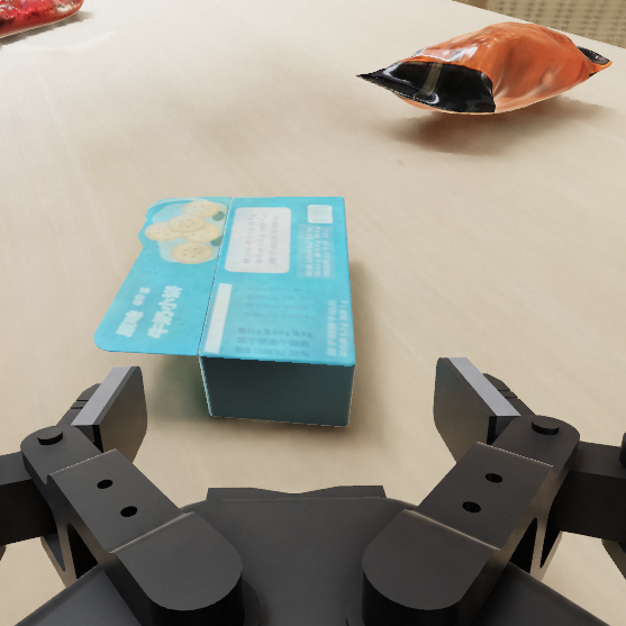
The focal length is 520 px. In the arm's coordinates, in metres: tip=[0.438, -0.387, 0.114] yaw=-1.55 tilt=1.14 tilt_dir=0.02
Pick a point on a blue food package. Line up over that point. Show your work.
Blue food package: pixel (286, 289)
Going straight down, the gripper lands at: (289, 481)
Gap right in the picture ≈ 0.001 m
Gap up in the picture ≈ 0.068 m
Picture right, in the arm's axes = (cos(yaw), sin(yaw)) = (cos(-1.55), sin(-1.55)) = (0.021, -1.000)
Picture up, in the arm's axes = (-sin(yaw), cos(yaw)) = (1.000, 0.021)
Move = gap right × picture right + gap up × picture up = 0.001 × (0.021, -1.000) + 0.068 × (1.000, 0.021) = (0.068, 0.000) m
Goal = tip + move = (0.438, -0.387) + (0.068, 0.000) = (0.506, -0.387) m
Length of the move = √(0.068² + 0.000²) = 0.068 m
Lined up already (within 0.02 m)? 0.068 ≥ 0.02, so no
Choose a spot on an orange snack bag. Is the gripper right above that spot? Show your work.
Orange snack bag: pixel (525, 79)
Going straight down, the gripper lands at: (289, 481)
Gap right in the picture ≈ 0.179 m
Gap up in the picture ≈ 0.293 m
Picture right, in the arm's axes = (cos(yaw), sin(yaw)) = (cos(-1.55), sin(-1.55)) = (0.021, -1.000)
Picture up, in the arm's axes = (-sin(yaw), cos(yaw)) = (1.000, 0.021)
Move = gap right × picture right + gap up × picture up = 0.179 × (0.021, -1.000) + 0.293 × (1.000, 0.021) = (0.297, -0.173) m
Goal = tip + move = (0.438, -0.387) + (0.297, -0.173) = (0.735, -0.560) m
Length of the move = √(0.297² + (-0.173)²) = 0.344 m
Lined up (within 0.02 m)? 0.344 ≥ 0.02, so no
